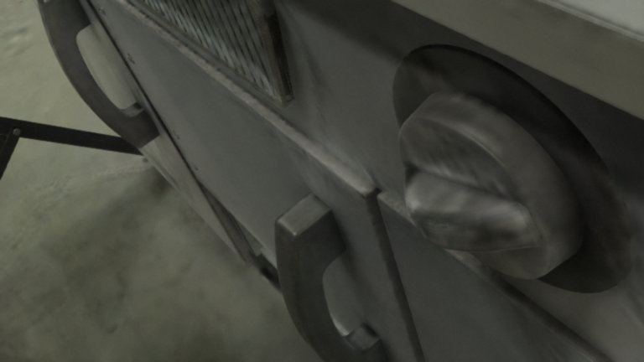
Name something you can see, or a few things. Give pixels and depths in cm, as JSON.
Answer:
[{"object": "stove knob", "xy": [465, 185], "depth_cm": 12.3}]

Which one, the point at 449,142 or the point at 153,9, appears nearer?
the point at 449,142

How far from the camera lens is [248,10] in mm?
173

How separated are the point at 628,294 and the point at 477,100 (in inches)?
1.79

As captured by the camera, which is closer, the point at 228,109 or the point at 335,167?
the point at 335,167

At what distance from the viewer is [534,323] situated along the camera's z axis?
0.156 m

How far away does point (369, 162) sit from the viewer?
0.185 m

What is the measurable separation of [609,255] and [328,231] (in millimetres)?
127

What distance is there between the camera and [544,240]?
0.114 metres

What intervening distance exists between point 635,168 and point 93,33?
1.259 ft

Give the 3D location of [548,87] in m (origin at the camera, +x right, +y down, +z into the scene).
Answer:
(0.035, -0.014, 0.102)

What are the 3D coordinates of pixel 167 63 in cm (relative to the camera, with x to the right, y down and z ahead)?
(-6.9, -5.3, 29.8)

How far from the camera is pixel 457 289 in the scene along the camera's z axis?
18.4 centimetres

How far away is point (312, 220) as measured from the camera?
22.7 centimetres

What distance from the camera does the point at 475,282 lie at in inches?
6.70

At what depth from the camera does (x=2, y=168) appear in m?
0.604

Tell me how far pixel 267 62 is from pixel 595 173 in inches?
4.13

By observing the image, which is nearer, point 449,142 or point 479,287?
point 449,142
